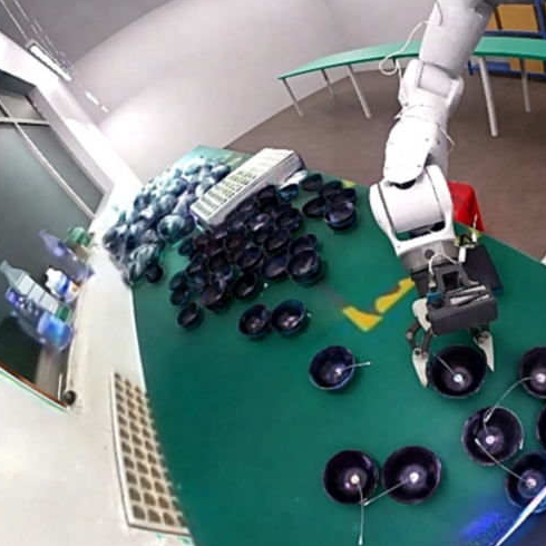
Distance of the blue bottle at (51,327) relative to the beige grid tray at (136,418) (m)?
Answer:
0.301
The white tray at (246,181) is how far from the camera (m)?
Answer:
1.122
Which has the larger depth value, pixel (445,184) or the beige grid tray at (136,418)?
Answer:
beige grid tray at (136,418)
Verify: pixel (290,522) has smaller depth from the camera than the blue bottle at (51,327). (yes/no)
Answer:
yes
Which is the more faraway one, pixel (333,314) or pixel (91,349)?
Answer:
pixel (91,349)
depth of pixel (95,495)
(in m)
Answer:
0.362
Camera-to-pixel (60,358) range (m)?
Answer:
0.635
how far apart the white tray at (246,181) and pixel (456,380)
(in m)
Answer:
0.963
